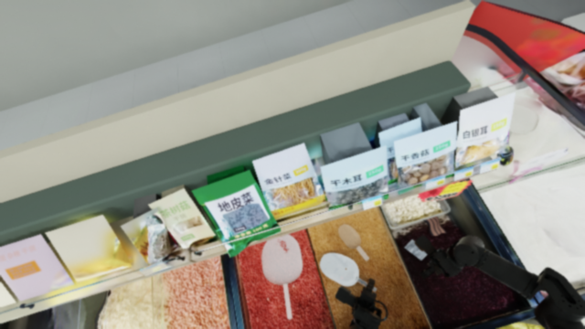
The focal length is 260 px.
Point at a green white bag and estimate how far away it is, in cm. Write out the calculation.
Pixel: (245, 198)
Opposite edges: (220, 180), (248, 235)
Size in pixels = √((248 - 220)² + (235 - 180)²) = 62 px
Real size ≈ 21.8 cm
Depth = focal length · real size / size in pixels = 260 · 21.8 / 62 = 91.4 cm
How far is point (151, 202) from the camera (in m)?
0.94
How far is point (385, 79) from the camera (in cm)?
96.5
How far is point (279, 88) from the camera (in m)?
0.87
